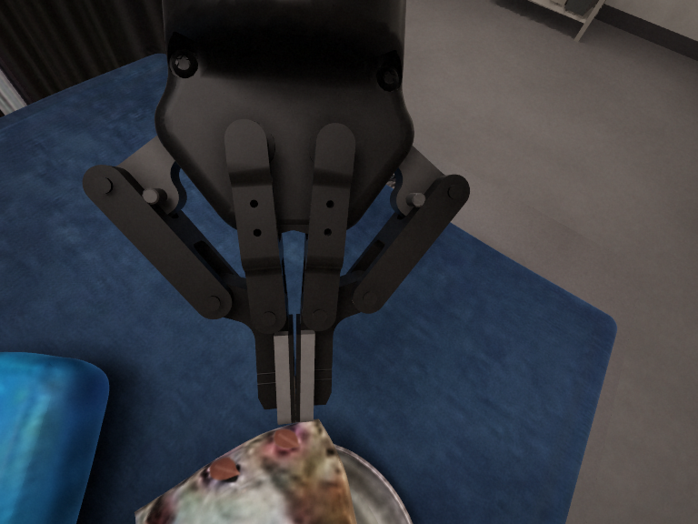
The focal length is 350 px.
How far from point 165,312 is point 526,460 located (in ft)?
0.923

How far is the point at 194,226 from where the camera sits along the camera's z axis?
130 millimetres

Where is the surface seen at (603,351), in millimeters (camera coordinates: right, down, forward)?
(214, 75, 291)

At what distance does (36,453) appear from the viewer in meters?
0.160

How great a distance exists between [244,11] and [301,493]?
184mm

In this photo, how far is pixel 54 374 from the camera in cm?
17.6

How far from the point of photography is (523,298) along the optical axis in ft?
1.011

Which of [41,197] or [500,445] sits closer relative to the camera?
[500,445]

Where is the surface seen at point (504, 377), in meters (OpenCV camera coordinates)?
(0.121, 0.090, 0.269)

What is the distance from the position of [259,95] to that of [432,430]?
0.766 feet

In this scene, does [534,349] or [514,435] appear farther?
[534,349]

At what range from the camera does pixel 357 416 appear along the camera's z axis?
24.1 centimetres

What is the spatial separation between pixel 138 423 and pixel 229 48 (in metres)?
0.230

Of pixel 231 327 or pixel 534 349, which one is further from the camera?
pixel 534 349

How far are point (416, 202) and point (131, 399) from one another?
0.229 metres

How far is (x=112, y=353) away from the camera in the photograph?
242 mm

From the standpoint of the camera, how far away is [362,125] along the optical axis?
4.44 inches

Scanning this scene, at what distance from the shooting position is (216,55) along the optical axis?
0.327ft

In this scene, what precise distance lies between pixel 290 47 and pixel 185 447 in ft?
0.762

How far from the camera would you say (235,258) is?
0.292 meters

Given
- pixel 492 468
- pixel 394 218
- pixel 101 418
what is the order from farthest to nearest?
pixel 492 468 → pixel 101 418 → pixel 394 218

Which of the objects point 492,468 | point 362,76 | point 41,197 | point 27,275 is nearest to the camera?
point 362,76

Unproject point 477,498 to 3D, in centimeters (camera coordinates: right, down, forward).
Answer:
(8.4, 15.3, 22.5)
